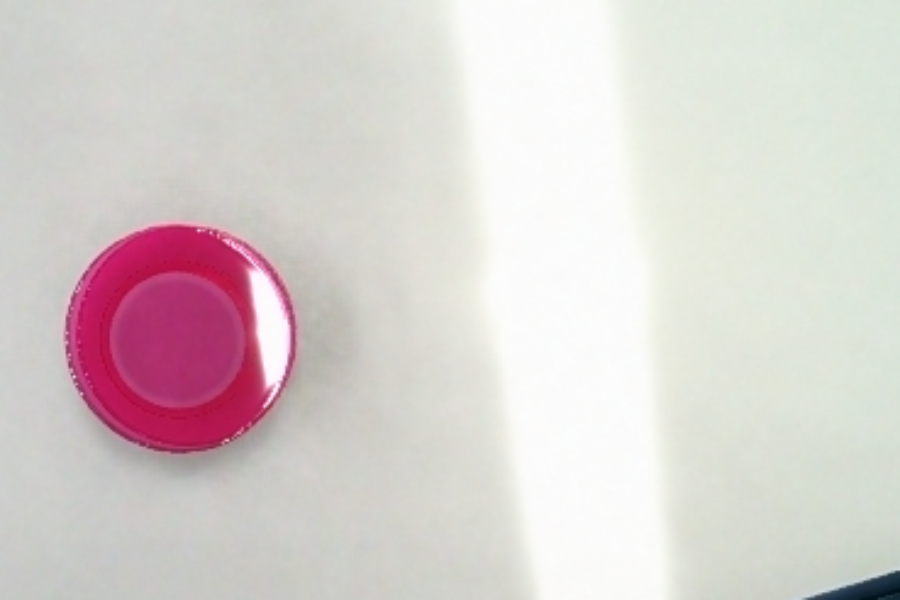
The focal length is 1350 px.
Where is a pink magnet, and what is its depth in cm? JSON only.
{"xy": [191, 359], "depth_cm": 17.7}
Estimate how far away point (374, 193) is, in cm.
18.6
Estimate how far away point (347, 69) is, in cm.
18.3
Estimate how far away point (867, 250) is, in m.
0.184
